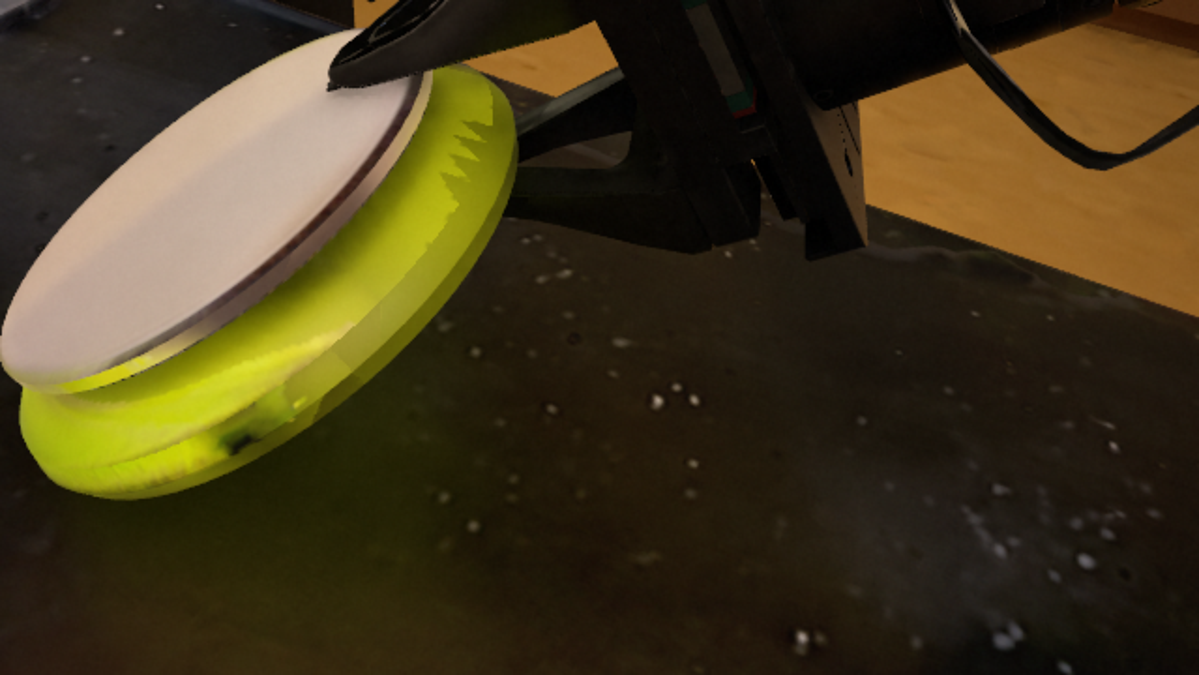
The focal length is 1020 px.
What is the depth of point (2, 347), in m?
0.22
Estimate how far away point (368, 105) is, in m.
0.22
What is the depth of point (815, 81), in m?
0.19
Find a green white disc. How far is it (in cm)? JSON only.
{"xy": [207, 372], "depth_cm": 19.5}
